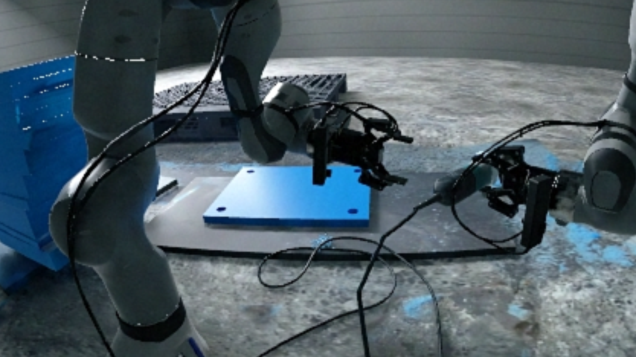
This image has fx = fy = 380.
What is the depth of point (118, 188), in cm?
39.8
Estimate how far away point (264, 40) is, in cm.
58.4
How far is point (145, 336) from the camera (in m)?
0.469
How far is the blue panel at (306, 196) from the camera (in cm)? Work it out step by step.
Real span ≈ 46.3 cm
Edges: (218, 196), (370, 196)
Span in pixels = 370 - 218 = 152 px
Distance from the camera = focal length * real span / span in pixels = 380 * 46.3 / 152 = 115.8 cm
